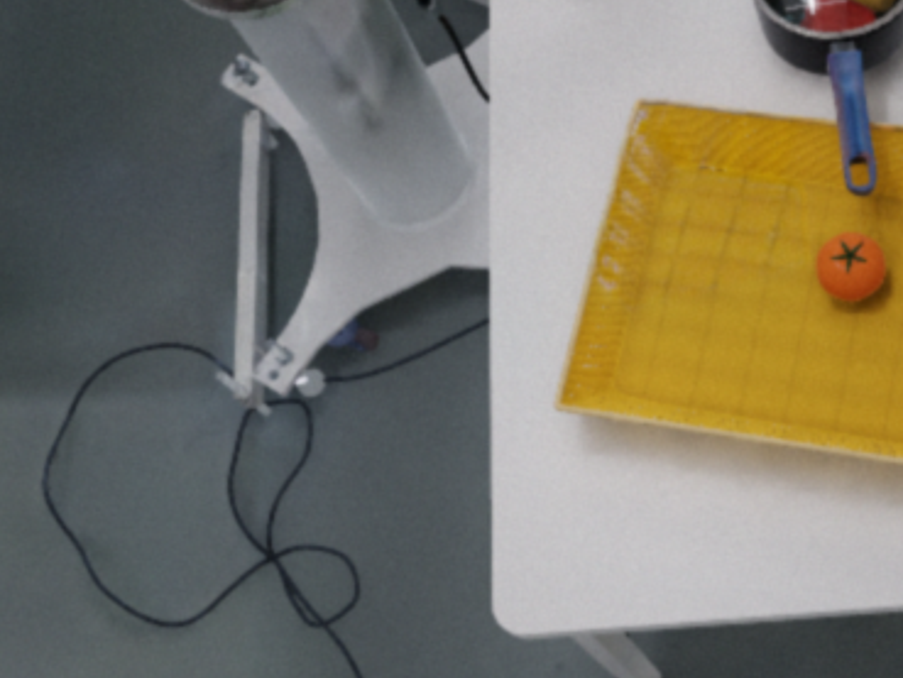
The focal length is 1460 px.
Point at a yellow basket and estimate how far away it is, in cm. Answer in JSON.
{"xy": [679, 341], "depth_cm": 139.1}
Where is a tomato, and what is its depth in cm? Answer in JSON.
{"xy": [857, 253], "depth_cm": 134.4}
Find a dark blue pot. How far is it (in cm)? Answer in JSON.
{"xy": [855, 57], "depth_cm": 139.5}
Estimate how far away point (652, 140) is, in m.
1.444
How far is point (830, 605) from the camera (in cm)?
129.2
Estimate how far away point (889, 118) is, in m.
1.460
